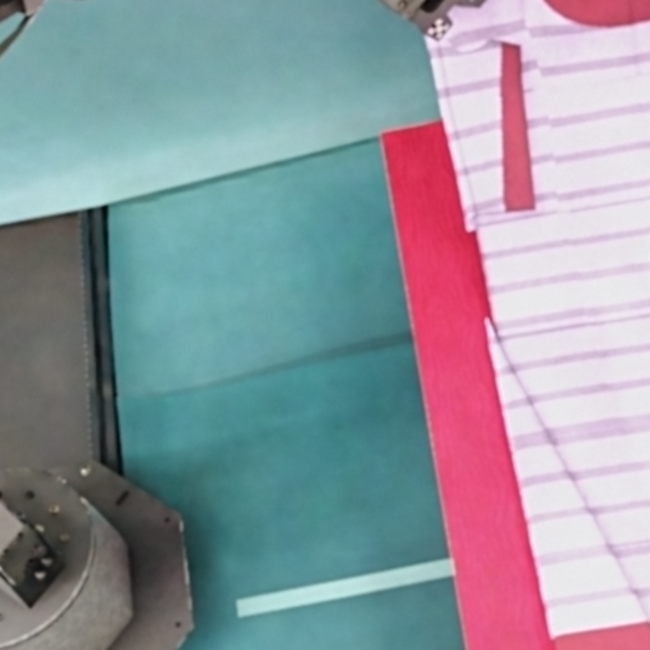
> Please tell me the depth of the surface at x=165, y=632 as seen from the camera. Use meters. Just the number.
0.771
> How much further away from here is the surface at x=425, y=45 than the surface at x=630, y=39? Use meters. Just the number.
0.171
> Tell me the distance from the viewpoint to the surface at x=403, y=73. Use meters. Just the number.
1.006
